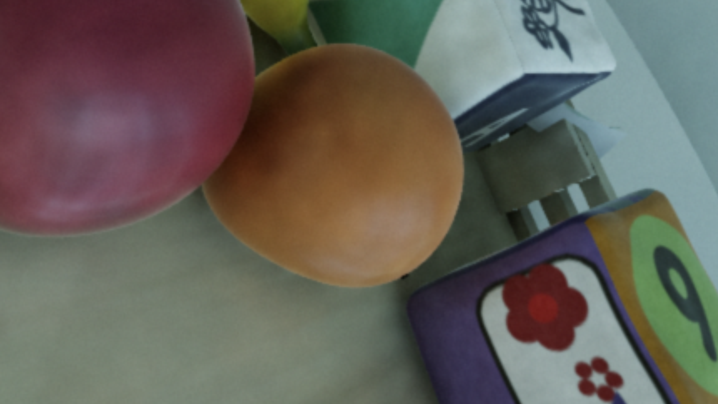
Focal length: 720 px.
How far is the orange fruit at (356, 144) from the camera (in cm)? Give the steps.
Actual size ≈ 6.4 cm
Edges: (293, 271), (398, 60)
Size in pixels = sqrt((398 - 293)^2 + (271 - 60)^2) = 236 px
Distance from the camera = focal length * actual size / size in pixels = 720 * 6.4 / 236 = 19.5 cm
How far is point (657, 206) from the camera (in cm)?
25.8
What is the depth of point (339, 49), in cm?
20.0
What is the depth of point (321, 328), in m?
0.23
